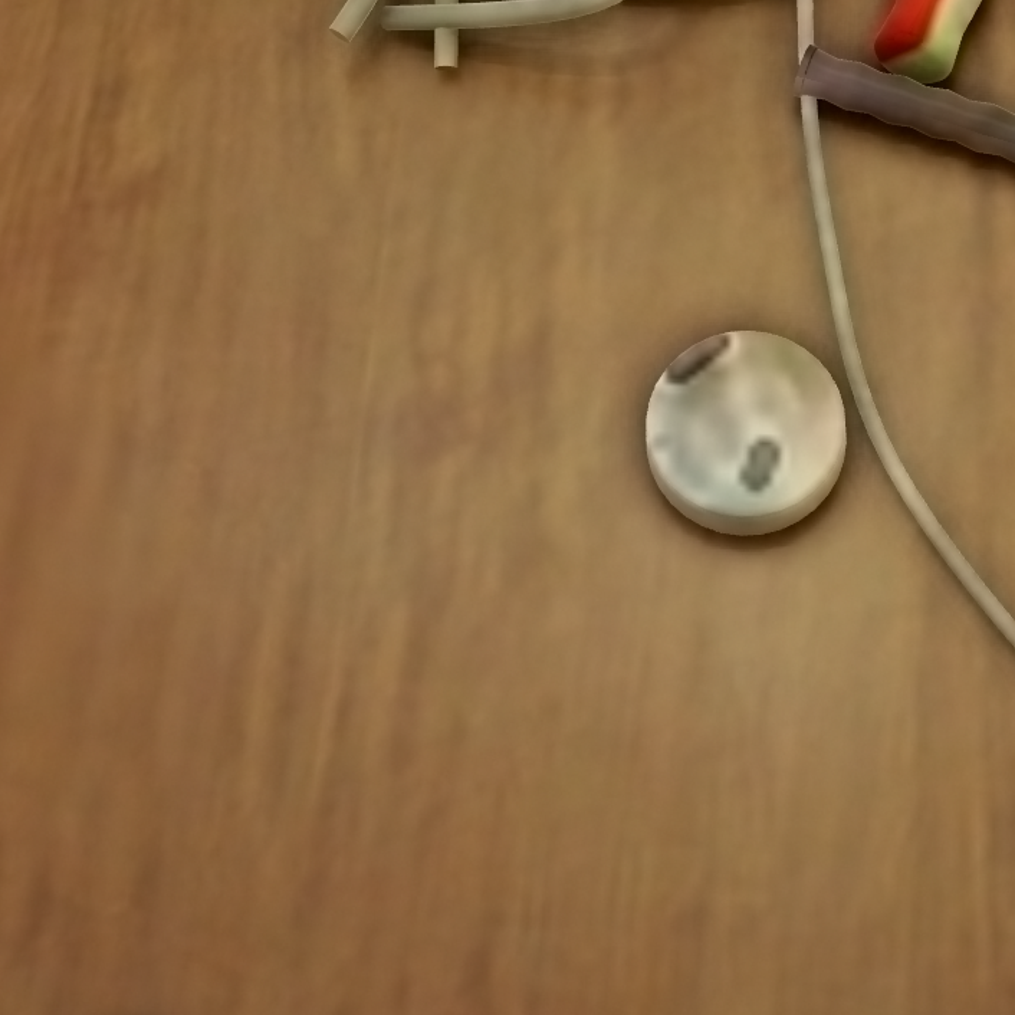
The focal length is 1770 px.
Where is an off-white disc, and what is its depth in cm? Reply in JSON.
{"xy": [719, 423], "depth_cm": 22.5}
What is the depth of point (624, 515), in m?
0.232
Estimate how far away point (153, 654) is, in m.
0.231
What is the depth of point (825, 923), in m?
0.209
